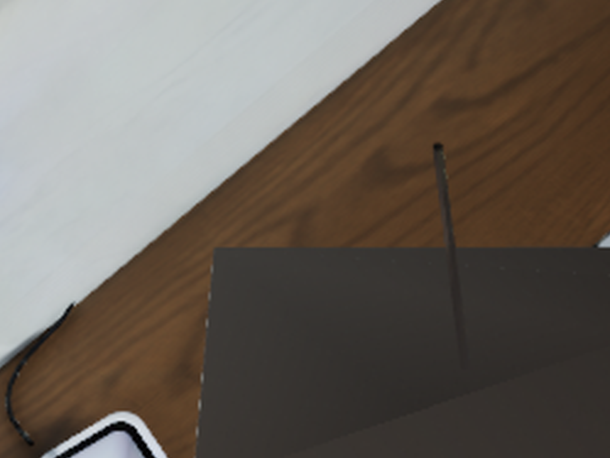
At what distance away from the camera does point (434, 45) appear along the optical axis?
4643 millimetres

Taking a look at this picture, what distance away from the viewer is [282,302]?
2350mm

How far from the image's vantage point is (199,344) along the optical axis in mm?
4502

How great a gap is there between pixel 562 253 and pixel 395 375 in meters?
0.08

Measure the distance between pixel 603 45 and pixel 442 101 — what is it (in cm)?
13.0

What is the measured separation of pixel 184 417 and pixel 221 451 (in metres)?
2.15

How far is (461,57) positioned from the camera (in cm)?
463.4

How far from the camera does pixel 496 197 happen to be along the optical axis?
4555 mm

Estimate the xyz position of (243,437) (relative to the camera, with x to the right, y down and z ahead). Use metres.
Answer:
(-0.023, 0.078, 2.315)

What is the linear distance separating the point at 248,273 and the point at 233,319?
22mm

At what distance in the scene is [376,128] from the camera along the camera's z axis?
4.60 m

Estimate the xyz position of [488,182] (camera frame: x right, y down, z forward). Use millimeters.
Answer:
(136, -34, 4563)

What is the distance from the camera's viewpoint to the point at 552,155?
15.001ft

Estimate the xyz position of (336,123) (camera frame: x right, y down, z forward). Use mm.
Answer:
(24, -79, 4608)

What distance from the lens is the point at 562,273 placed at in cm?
234.6

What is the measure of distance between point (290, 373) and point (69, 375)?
217.3 cm

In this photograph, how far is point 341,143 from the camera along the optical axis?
15.083 ft
